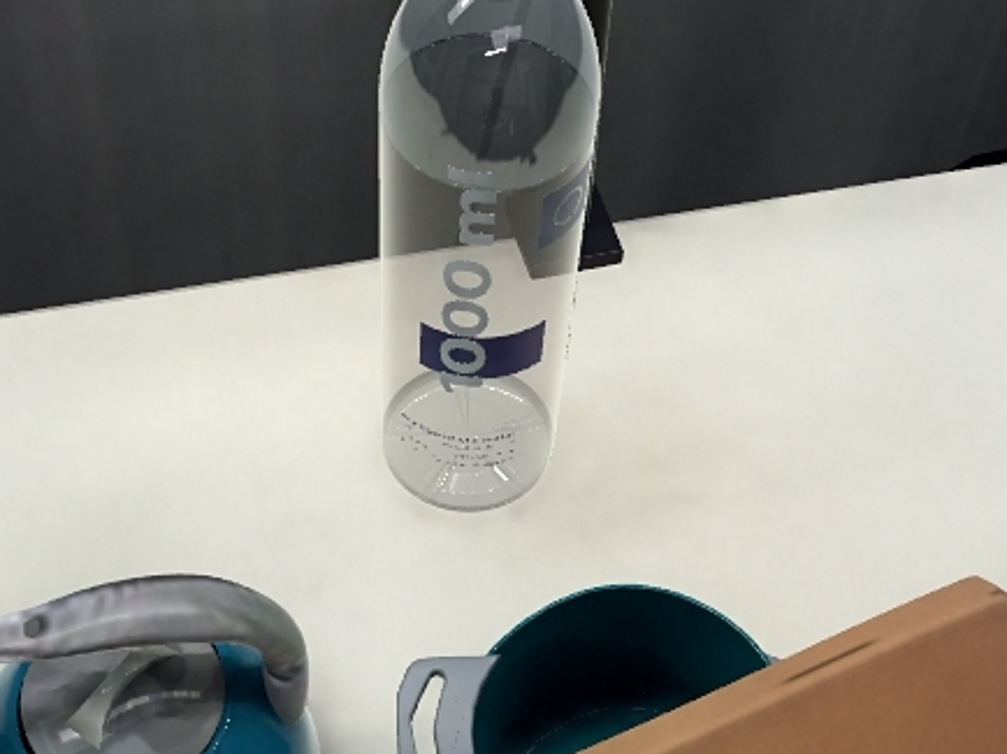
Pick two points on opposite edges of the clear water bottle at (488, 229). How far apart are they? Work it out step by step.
Actual size ~ 7.0 cm
Edge pixels: (380, 229), (582, 229)
Size in the image = 582 - 380 = 202 px
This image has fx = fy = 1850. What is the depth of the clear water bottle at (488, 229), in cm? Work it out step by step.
Distance from the camera = focal length * actual size / size in the image = 1850 * 7.0 / 202 = 64.1 cm
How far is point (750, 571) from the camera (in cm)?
75.1
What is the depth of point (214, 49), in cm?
128.0
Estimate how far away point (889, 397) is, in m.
0.807
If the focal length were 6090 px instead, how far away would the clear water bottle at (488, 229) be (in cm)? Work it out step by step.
Distance from the camera = focal length * actual size / size in the image = 6090 * 7.0 / 202 = 211.0 cm
